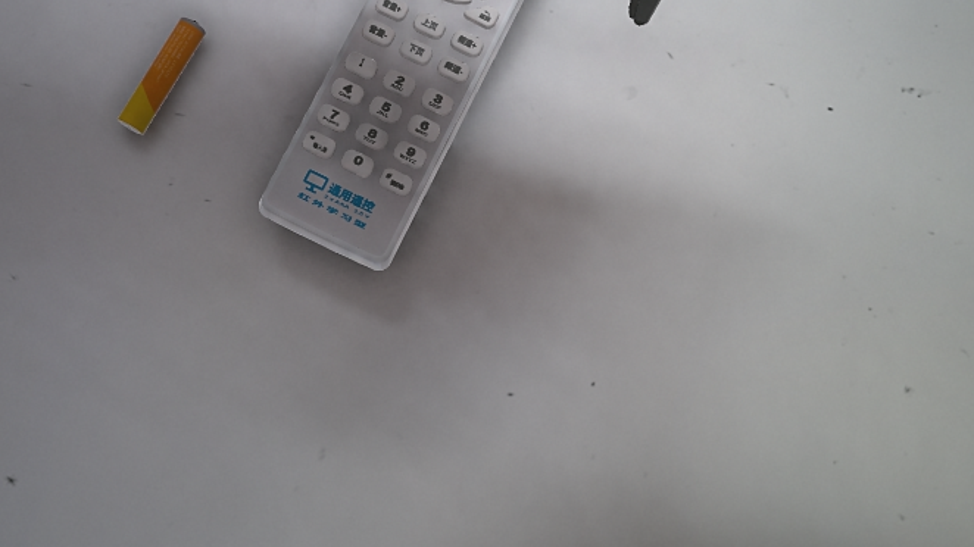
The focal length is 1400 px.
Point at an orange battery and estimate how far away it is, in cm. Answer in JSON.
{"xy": [183, 41], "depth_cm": 48.6}
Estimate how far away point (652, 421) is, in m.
0.485
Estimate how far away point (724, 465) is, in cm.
48.4
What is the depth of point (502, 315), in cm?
48.8
